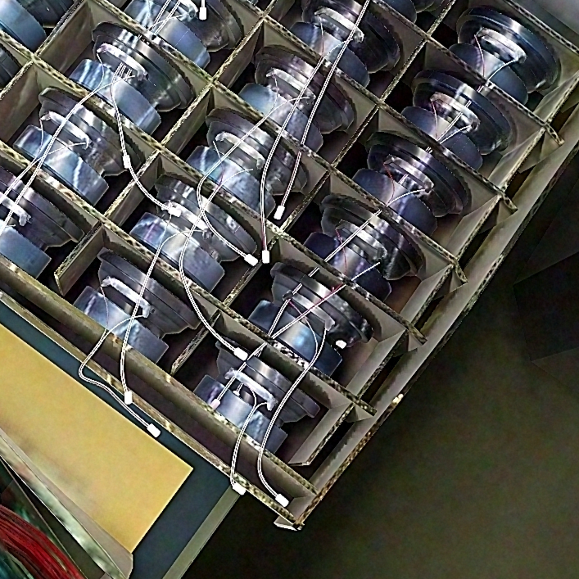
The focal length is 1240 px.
Query: What's the camera's distance to the spot at pixel (137, 490) (meters)? Digits only.
Result: 0.614
Query: The spot at pixel (165, 66) is how far from the spot at pixel (565, 135) (meters)? Digits only.
Result: 0.217
Query: how far is it the spot at pixel (233, 175) to the spot at pixel (130, 105)
Use meters. Digits only.
Result: 0.063
